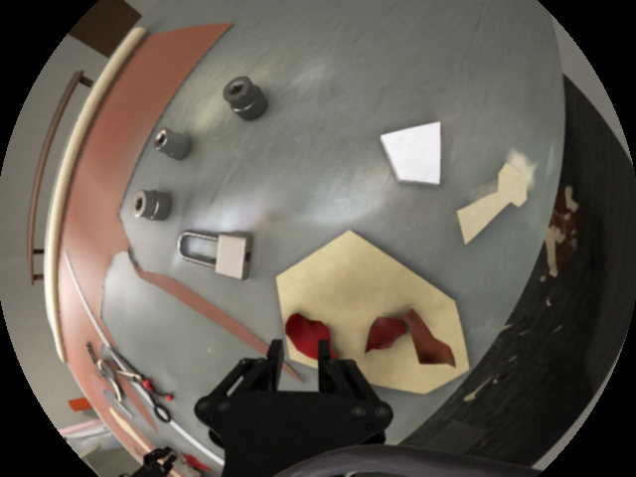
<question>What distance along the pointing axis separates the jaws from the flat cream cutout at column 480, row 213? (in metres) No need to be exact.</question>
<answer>0.06 metres</answer>
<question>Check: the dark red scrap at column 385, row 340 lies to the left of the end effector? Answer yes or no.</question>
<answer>no</answer>
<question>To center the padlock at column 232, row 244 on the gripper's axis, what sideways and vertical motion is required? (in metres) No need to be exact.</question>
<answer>0.08 metres left, then 0.06 metres up</answer>
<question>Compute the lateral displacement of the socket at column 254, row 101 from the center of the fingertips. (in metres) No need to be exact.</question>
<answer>0.06 metres left</answer>
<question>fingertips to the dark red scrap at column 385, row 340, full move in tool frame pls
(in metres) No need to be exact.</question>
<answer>0.08 metres right, then 0.03 metres down, then 0.05 metres forward</answer>
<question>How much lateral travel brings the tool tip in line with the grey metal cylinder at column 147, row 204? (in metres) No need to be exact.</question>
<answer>0.20 metres left</answer>
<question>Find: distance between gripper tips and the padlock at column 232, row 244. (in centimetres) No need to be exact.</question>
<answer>13 centimetres</answer>
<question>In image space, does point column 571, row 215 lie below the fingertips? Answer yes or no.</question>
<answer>no</answer>
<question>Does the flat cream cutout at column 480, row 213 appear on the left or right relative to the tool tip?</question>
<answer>right</answer>
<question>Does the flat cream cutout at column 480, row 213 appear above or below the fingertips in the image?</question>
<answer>above</answer>
